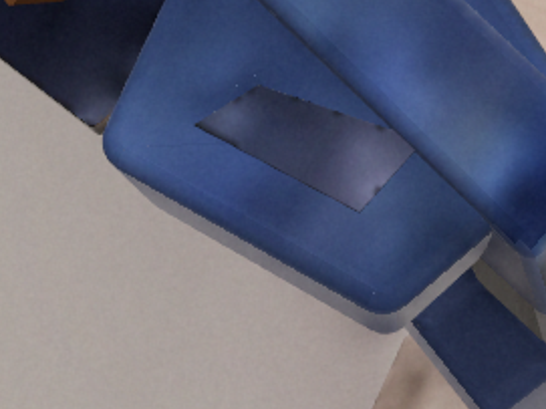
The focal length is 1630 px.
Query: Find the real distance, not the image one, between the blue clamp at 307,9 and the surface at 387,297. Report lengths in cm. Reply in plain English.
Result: From the blue clamp at 307,9 to the surface at 387,297 it is 3.6 centimeters.
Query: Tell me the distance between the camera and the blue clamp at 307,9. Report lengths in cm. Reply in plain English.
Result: The blue clamp at 307,9 sits 19.9 centimeters from the camera.
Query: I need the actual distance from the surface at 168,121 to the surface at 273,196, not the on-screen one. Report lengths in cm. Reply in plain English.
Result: The real-world distance between the surface at 168,121 and the surface at 273,196 is approximately 1.6 centimeters.
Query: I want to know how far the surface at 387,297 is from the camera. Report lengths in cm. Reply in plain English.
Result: From the viewpoint of this photo, the surface at 387,297 is 19.6 centimeters away.
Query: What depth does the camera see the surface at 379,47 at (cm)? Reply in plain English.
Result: The surface at 379,47 has a depth from the camera of 19.8 centimeters.
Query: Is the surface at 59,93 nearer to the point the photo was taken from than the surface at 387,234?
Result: No
